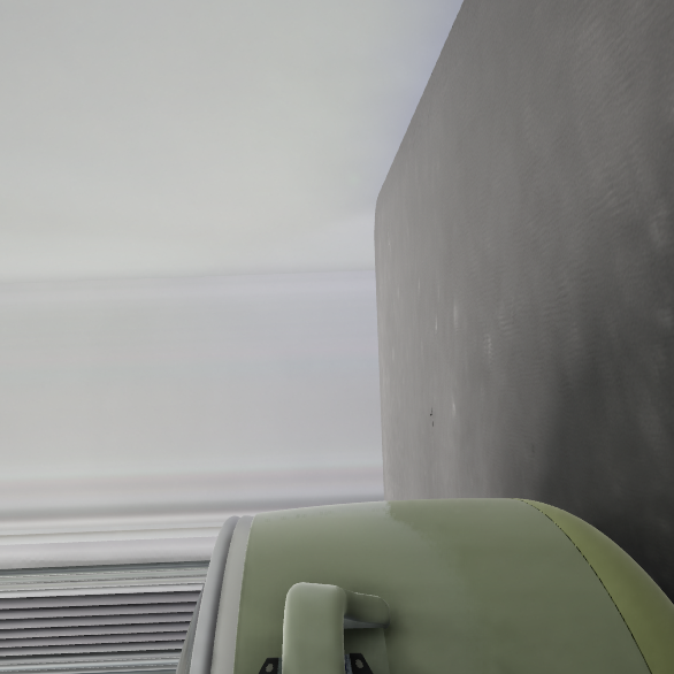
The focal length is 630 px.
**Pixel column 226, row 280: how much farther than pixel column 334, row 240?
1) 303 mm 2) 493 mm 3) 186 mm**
1

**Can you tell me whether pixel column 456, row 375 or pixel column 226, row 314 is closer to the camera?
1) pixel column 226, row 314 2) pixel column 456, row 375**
2

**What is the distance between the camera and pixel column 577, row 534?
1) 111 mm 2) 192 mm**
2

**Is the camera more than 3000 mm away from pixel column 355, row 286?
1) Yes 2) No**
2

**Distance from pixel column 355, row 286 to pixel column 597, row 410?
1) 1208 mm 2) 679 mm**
1

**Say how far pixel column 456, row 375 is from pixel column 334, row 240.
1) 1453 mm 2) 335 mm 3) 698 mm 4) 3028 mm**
3

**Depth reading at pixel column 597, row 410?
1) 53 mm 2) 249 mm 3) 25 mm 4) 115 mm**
2

